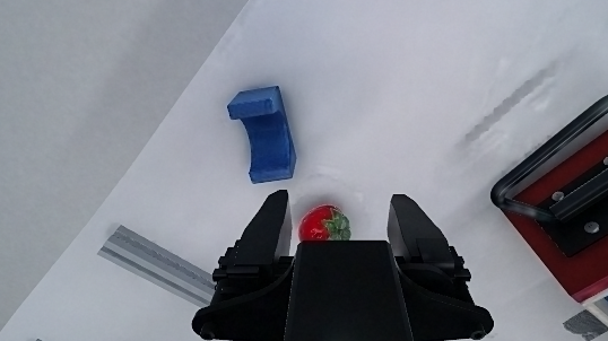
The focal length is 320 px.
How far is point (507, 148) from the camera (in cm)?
24.5
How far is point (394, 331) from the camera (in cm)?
7.1
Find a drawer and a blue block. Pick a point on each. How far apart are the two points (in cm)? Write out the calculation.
Drawer: at (597, 218), depth ≈ 20.2 cm
Blue block: at (261, 121), depth ≈ 22.4 cm
Difference across the image ≈ 22.6 cm
Depth difference = 22.4 - 20.2 = 2.2 cm
Total distance = sqrt(difference across the image^2 + depth difference^2) = sqrt(22.6^2 + 2.2^2) = 22.7 cm
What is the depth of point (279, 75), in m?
0.221
